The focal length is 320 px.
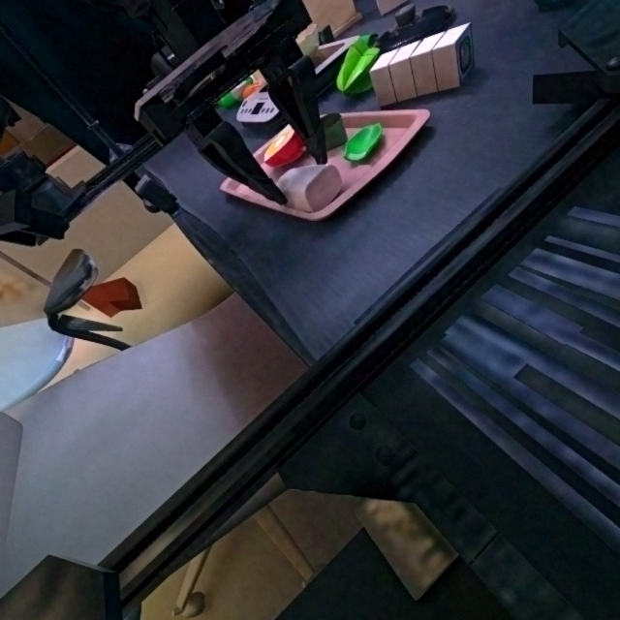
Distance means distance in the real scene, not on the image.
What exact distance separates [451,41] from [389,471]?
0.35 meters

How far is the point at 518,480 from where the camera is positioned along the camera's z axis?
11.8cm

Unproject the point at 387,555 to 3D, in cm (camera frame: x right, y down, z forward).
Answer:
(6.9, 21.9, 28.9)

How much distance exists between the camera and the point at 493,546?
0.11 metres

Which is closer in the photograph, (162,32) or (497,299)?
(497,299)

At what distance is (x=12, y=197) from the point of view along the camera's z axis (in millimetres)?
261

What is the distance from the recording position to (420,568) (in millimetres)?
274

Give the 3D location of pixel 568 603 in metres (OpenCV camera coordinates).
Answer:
(0.075, 0.086, 0.095)

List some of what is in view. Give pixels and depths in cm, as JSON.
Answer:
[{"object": "white block", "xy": [383, 84], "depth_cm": 34.1}, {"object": "green toy food", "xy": [352, 81], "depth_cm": 38.7}]

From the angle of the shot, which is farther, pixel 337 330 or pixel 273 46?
pixel 273 46

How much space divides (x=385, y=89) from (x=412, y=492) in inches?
14.87

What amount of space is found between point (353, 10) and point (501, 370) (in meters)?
0.81

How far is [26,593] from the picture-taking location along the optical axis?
0.15 meters

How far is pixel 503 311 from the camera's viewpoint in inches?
6.24

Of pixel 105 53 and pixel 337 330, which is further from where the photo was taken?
pixel 105 53

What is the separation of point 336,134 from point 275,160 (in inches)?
2.84

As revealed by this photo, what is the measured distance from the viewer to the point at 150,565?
0.468ft

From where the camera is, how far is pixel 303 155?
373 millimetres
